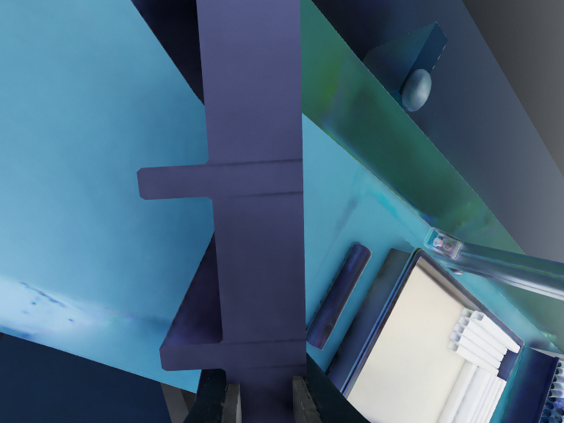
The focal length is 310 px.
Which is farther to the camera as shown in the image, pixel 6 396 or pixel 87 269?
pixel 6 396

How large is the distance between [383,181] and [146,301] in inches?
19.87

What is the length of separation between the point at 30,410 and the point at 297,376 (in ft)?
4.69

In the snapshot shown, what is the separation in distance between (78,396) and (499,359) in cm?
131.9

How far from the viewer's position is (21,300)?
30.1cm

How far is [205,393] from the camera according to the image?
6.4 cm

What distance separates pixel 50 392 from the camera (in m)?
1.01

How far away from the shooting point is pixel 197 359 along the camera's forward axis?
0.07 meters

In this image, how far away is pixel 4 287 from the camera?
29.1 cm

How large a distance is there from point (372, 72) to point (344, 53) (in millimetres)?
975

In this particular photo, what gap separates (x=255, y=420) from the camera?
7.1 centimetres

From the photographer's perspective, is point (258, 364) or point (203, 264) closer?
point (258, 364)

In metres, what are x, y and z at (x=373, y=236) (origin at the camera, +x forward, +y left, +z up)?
(0.570, -0.157, -0.043)

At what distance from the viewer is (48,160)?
0.30m

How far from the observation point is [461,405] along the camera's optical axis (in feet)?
2.33

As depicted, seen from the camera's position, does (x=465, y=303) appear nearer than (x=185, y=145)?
No

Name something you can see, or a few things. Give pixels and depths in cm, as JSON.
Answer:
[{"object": "dark purple tube", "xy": [341, 291], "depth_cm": 50.8}, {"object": "white rod", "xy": [460, 388], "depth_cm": 70.8}, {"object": "dark purple slab", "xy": [231, 302], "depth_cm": 6.5}, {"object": "dark blue tray", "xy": [369, 326], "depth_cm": 53.9}]

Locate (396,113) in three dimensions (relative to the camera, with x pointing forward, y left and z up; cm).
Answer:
(65.6, -22.6, 19.8)
